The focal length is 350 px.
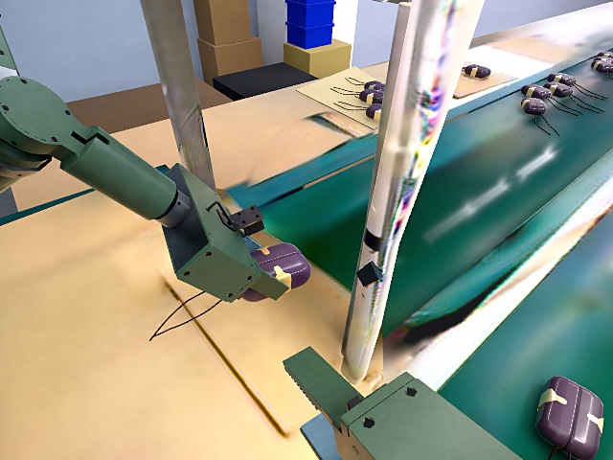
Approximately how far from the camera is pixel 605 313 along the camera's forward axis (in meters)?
0.621

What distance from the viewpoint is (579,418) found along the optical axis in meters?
0.453

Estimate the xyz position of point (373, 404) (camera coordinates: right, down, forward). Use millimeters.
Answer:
(30, 80, 158)

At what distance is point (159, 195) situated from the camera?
303 millimetres

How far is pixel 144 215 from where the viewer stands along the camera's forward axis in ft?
1.017

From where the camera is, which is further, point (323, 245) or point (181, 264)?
point (323, 245)

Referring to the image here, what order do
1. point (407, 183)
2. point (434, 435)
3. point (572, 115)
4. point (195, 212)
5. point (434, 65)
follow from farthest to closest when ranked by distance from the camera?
point (572, 115)
point (195, 212)
point (407, 183)
point (434, 65)
point (434, 435)

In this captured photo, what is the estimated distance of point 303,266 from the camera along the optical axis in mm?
445

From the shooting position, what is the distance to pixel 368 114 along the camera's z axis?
115.2cm

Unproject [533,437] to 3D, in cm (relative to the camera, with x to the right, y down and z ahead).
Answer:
(30.8, 28.2, 46.9)

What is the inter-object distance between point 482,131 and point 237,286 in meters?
1.104

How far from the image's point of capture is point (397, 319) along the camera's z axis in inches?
23.69

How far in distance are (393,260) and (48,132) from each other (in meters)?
0.284

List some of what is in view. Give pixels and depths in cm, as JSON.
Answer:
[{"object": "flat beige sheet", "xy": [317, 91], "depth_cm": 133.2}, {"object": "white post", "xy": [430, 68], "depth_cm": 19.4}, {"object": "purple plastic gadget", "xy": [277, 249], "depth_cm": 46.6}]

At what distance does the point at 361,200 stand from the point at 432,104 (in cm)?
64.6

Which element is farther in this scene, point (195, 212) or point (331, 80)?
point (331, 80)

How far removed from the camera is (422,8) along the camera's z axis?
0.598 feet

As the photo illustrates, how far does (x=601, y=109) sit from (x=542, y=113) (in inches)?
11.37
